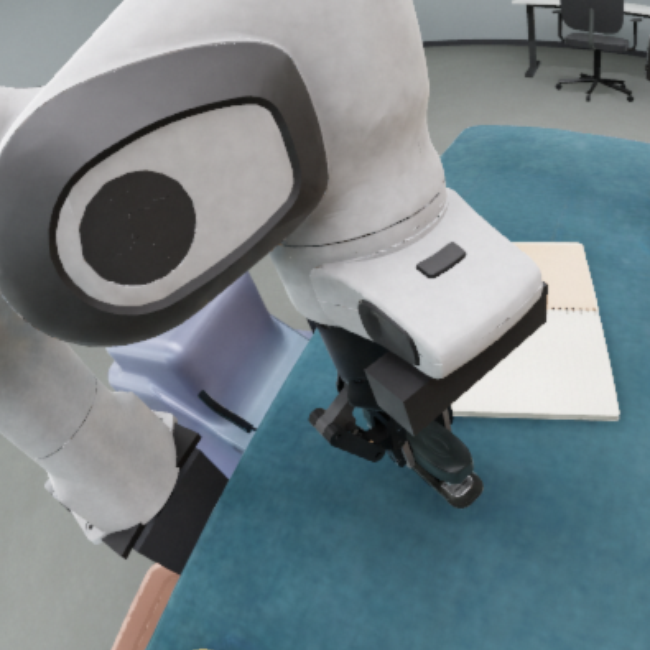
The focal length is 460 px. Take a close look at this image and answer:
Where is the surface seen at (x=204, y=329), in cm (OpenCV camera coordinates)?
(-17.5, 0.3, 66.1)

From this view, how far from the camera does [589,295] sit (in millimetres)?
502

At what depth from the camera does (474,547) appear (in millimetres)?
341

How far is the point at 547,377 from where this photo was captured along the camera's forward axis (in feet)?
1.42

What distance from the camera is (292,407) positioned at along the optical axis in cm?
51.6

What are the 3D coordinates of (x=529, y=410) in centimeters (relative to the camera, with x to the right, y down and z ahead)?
(19.7, 8.0, 41.1)

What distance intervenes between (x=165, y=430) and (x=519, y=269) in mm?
464

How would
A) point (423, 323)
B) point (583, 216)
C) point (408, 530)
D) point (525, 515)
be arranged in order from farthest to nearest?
point (583, 216) → point (408, 530) → point (525, 515) → point (423, 323)

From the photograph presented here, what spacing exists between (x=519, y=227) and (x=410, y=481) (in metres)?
0.43

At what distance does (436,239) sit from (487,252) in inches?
0.84

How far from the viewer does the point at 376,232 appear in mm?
176

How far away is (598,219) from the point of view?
2.024ft

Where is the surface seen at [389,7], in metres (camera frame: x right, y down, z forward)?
(0.015, -0.108, 0.131)

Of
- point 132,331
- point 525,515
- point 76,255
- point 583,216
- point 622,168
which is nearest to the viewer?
point 76,255

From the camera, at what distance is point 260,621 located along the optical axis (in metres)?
0.35

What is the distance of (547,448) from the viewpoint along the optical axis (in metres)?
0.39

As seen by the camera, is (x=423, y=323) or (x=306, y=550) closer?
(x=423, y=323)

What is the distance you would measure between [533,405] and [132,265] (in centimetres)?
40.0

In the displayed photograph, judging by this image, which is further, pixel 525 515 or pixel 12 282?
pixel 525 515

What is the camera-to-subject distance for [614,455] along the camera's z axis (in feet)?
1.17

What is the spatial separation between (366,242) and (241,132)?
7.4 centimetres

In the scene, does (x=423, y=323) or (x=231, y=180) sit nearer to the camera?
(x=231, y=180)

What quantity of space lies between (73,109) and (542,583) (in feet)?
1.33
